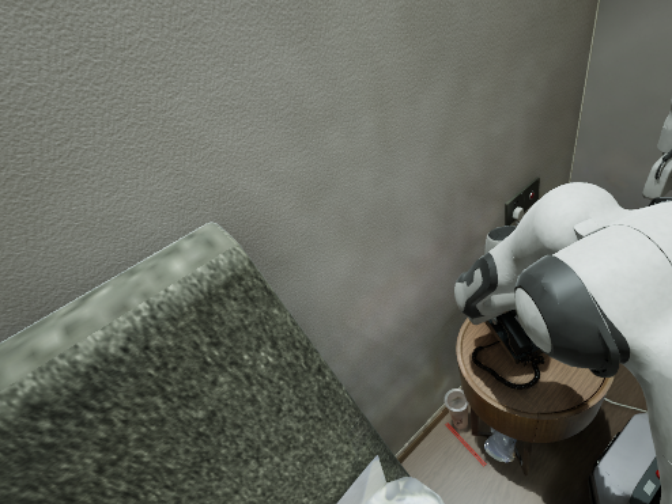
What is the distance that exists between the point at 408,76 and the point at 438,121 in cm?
11.6

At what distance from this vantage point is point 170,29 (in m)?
0.450

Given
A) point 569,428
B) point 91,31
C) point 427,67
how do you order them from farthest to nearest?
point 569,428 > point 427,67 > point 91,31

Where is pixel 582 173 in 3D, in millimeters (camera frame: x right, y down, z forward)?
(860, -267, 1078)

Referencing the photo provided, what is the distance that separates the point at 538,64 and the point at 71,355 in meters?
1.032

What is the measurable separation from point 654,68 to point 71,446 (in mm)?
1359

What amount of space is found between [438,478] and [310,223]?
1.077 meters

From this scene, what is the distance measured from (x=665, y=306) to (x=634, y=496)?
2.982ft

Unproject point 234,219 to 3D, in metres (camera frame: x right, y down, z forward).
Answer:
(-0.138, -0.041, 0.555)

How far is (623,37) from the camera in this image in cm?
83.2

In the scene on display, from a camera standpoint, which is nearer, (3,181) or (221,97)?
(3,181)

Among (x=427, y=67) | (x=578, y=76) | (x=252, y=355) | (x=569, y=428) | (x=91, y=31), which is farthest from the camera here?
(x=578, y=76)

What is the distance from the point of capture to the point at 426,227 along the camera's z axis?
31.37 inches

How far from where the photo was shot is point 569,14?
806 mm

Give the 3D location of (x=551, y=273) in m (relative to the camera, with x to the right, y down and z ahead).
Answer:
(0.188, 0.020, 0.264)

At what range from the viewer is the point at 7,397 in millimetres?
392

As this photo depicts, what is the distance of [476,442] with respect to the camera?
1.136 m

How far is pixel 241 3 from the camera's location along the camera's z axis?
47.4 cm

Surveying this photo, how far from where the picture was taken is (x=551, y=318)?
0.252m

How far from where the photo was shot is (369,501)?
656mm

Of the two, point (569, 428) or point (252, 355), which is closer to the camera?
point (252, 355)

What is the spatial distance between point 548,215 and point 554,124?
2.628 ft

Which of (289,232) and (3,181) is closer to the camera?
(3,181)
